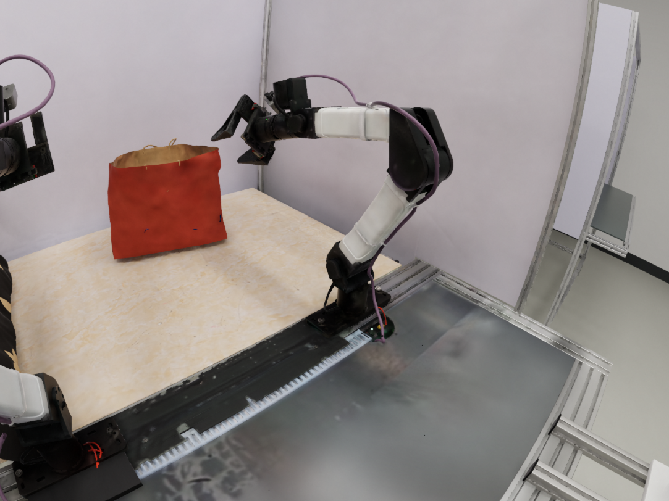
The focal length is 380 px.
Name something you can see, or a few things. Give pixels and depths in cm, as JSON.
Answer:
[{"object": "red paper bag", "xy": [142, 194], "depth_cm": 79.7}]

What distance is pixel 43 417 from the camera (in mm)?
327

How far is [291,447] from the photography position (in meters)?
0.498

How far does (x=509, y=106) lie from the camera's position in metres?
0.702

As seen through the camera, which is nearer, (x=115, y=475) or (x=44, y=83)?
(x=115, y=475)

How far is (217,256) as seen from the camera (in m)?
0.949

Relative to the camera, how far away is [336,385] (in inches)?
24.11

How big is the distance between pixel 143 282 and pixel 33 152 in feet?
1.450

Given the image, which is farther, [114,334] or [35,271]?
[35,271]

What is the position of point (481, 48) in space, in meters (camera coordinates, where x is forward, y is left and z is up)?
(0.698, -0.321, 0.445)

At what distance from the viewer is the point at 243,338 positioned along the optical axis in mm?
697

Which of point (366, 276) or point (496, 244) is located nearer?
point (366, 276)

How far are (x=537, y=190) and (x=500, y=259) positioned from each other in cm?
19.5

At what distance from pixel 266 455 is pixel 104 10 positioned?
3.871ft

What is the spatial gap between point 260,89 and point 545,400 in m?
1.304

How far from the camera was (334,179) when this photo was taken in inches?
45.96

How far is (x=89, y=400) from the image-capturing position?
51.2 cm

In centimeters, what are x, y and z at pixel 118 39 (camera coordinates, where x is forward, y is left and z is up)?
(86.0, 64.3, 62.3)
